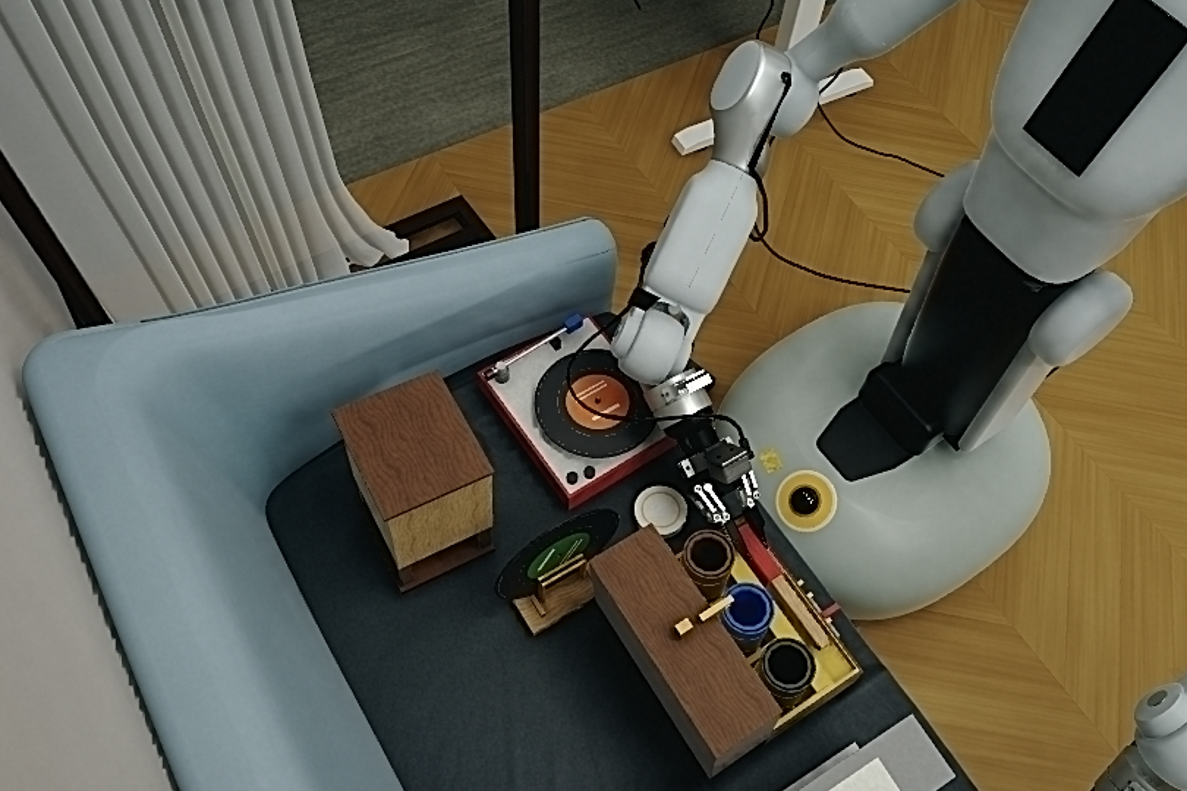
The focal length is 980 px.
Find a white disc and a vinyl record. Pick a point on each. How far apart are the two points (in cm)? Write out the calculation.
White disc: at (658, 500), depth ≈ 133.8 cm
Vinyl record: at (535, 560), depth ≈ 116.1 cm
Difference in the image plane ≈ 15.5 cm
Depth difference = 133.8 - 116.1 = 17.7 cm
Distance = √(difference in the image plane² + depth difference²) = √(15.5² + 17.7²) = 23.5 cm
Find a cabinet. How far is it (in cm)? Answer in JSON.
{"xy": [409, 506], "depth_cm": 107.0}
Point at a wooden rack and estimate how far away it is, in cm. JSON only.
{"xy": [534, 605], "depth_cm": 124.9}
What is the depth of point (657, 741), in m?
1.192
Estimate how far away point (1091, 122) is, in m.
0.951
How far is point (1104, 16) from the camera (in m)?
0.913
